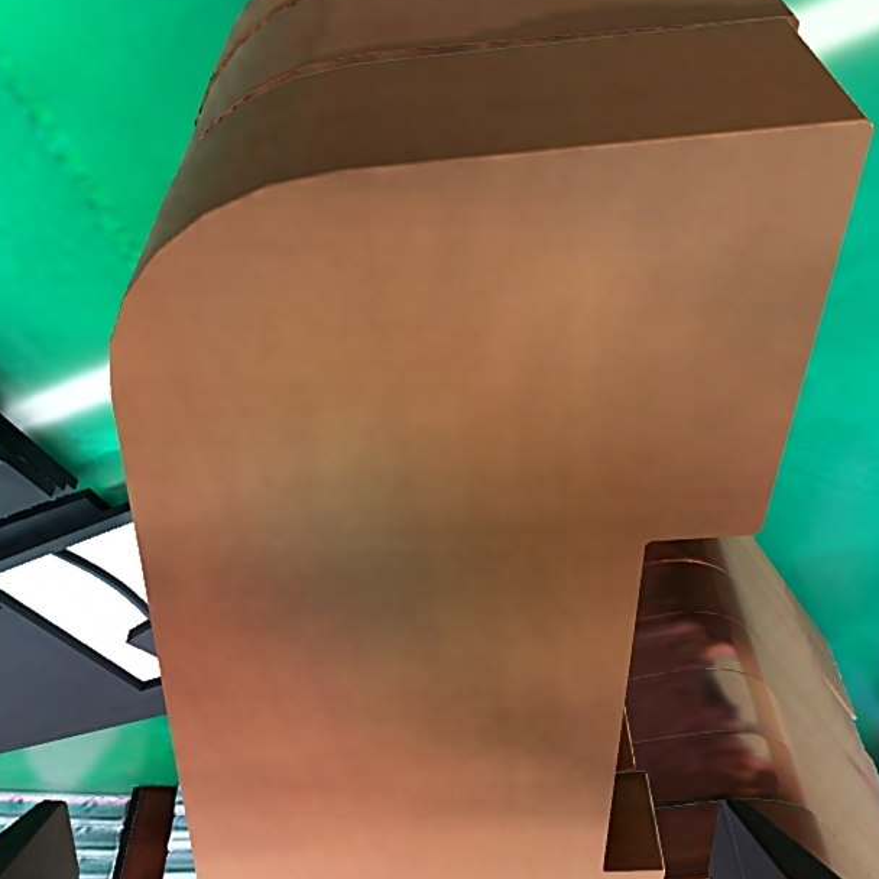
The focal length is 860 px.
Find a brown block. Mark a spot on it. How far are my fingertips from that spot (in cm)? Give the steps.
Where the fingertips would meet: pixel (394, 834), depth ~ 11.0 cm
Brown block: pixel (328, 301), depth ~ 5.5 cm
Ahead = object depth - fingertip depth = 5.5 - 11.0 = -5.5 cm
Right of the fingertips ~ -0.4 cm
Down from the fingertips ~ -6.2 cm
Distance = sqrt(ahead**2 + right**2 + down**2) = sqrt((-5.5)**2 + (-0.4)**2 + (-6.2)**2) = 8.3 cm
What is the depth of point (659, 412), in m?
0.06
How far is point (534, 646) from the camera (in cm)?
8.5
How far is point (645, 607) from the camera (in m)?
0.22
